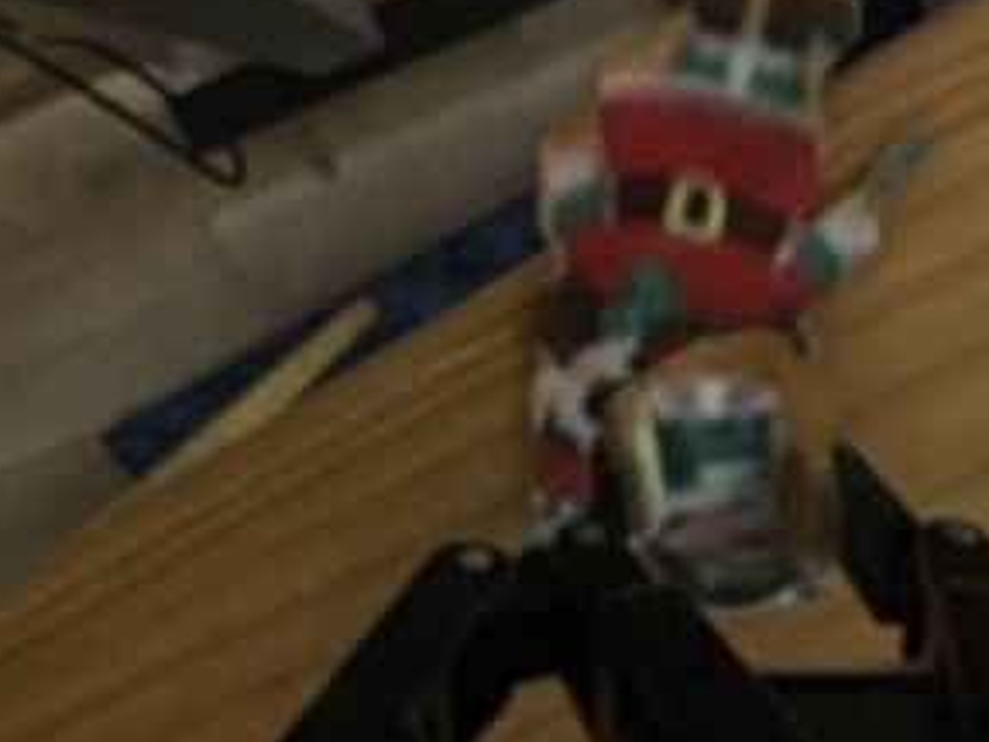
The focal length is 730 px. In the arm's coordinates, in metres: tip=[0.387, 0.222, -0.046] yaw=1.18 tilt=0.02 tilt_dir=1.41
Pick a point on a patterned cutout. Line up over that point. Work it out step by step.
Patterned cutout: pixel (712, 231)
Spot straight below the gripper: (691, 430)
Gap right in the picture ≈ 0.003 m
Gap up in the picture ≈ 0.054 m
Picture right, in the arm's axes = (cos(yaw), sin(yaw)) = (cos(1.18), sin(1.18)) = (0.381, 0.925)
Picture up, in the arm's axes = (-sin(yaw), cos(yaw)) = (-0.925, 0.381)
Move = gap right · picture right + gap up · picture up = 0.003 · (0.381, 0.925) + 0.054 · (-0.925, 0.381) = (-0.049, 0.023) m
New position = tip + move = (0.387, 0.222) + (-0.049, 0.023) = (0.338, 0.245) m
Distance to move = √((-0.049)² + 0.023²) = 0.054 m
Lined up before moving (within 0.02 m)? 0.054 ≥ 0.02, so no
